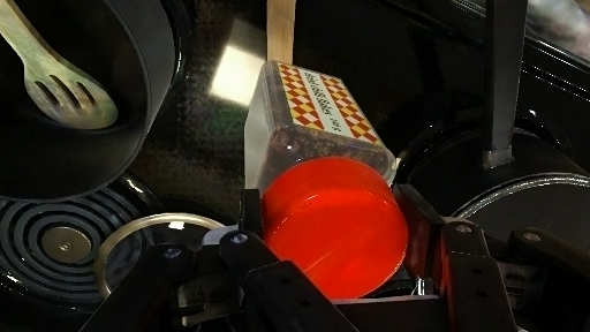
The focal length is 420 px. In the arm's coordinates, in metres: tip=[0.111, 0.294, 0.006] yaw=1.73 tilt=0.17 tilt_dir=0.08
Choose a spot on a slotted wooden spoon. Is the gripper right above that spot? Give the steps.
Slotted wooden spoon: pixel (47, 67)
Spot straight below the gripper: (320, 188)
Gap right in the image ≈ -0.181 m
Gap up in the image ≈ 0.005 m
Image right, in the arm's axes = (cos(yaw), sin(yaw)) = (cos(1.73), sin(1.73)) = (-0.159, 0.987)
Image up, in the arm's axes = (-sin(yaw), cos(yaw)) = (-0.987, -0.159)
Move = gap right · image right + gap up · image up = -0.181 · (-0.159, 0.987) + 0.005 · (-0.987, -0.159) = (0.024, -0.179) m
New position = tip + move = (0.111, 0.294) + (0.024, -0.179) = (0.135, 0.115) m
Length of the move = √(0.024² + (-0.179)²) = 0.181 m
Lined up (within 0.02 m)? 0.181 ≥ 0.02, so no
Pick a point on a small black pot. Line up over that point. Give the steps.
Small black pot: pixel (466, 164)
Spot straight below the gripper: (320, 188)
Gap right in the image ≈ 0.171 m
Gap up in the image ≈ -0.091 m (measured in the arm's xy plane; from this camera angle, the point appears above the landing spot)
Image right, in the arm's axes = (cos(yaw), sin(yaw)) = (cos(1.73), sin(1.73)) = (-0.159, 0.987)
Image up, in the arm's axes = (-sin(yaw), cos(yaw)) = (-0.987, -0.159)
Move = gap right · image right + gap up · image up = 0.171 · (-0.159, 0.987) + (-0.091) · (-0.987, -0.159) = (0.063, 0.183) m
New position = tip + move = (0.111, 0.294) + (0.063, 0.183) = (0.174, 0.477) m
Length of the move = √(0.063² + 0.183²) = 0.194 m
Lined up to begin with (within 0.02 m)? 0.194 ≥ 0.02, so no
